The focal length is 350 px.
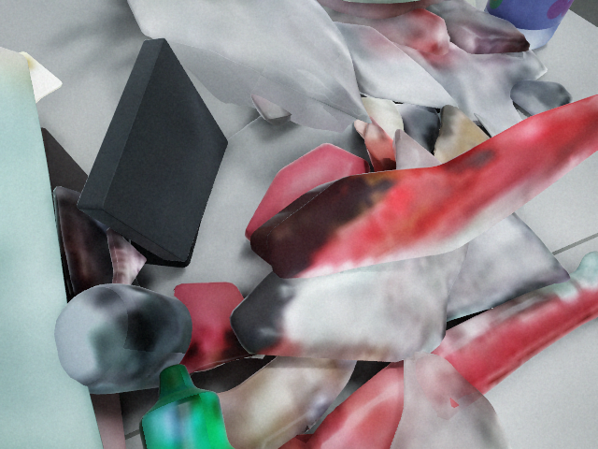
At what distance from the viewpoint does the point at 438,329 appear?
165mm

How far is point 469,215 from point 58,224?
18.8 cm

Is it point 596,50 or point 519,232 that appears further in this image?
point 596,50

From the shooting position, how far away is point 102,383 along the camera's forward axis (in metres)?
0.131

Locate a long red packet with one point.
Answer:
(486, 349)

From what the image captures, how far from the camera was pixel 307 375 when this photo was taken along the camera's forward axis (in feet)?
0.508

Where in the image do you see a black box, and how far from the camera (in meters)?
(150, 208), 0.176 meters

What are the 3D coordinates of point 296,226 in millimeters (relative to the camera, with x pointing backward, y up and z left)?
(-156, -1, 1)

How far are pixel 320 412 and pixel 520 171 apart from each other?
0.436ft

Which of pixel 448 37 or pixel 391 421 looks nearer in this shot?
pixel 391 421

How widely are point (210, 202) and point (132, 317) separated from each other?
110 mm

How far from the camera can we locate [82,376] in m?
0.129

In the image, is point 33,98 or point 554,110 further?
point 33,98

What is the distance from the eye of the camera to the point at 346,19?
298 millimetres

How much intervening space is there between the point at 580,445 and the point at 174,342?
0.635 feet

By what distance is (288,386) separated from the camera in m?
0.151

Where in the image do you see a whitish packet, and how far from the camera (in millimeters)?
[348, 309], 149 millimeters

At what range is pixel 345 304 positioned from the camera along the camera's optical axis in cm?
14.9

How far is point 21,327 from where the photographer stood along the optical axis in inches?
5.33

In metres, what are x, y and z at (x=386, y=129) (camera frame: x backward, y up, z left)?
(-0.225, 0.061, -0.057)
